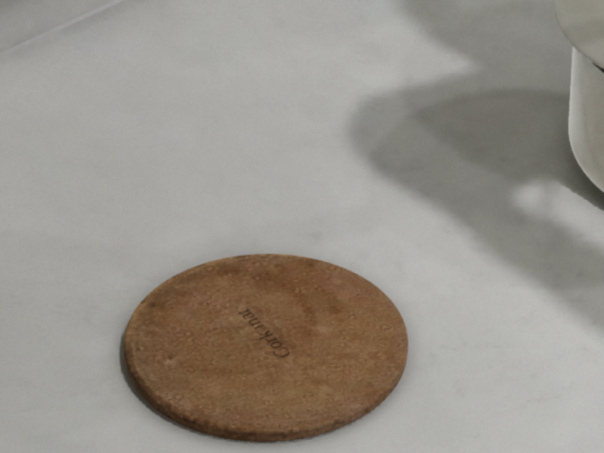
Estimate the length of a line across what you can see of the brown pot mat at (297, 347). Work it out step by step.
Real span ≈ 18.4 cm
Edge pixels: (123, 347), (408, 347)
Span in pixels = 408 - 123 = 285 px
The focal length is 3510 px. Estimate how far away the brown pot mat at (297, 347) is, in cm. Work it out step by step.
Depth = focal length × real span / span in pixels = 3510 × 18.4 / 285 = 226.6 cm
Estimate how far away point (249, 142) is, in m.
2.475
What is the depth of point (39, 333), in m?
2.293
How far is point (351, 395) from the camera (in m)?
2.239
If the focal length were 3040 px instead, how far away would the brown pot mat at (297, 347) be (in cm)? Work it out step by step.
Depth = focal length × real span / span in pixels = 3040 × 18.4 / 285 = 196.3 cm
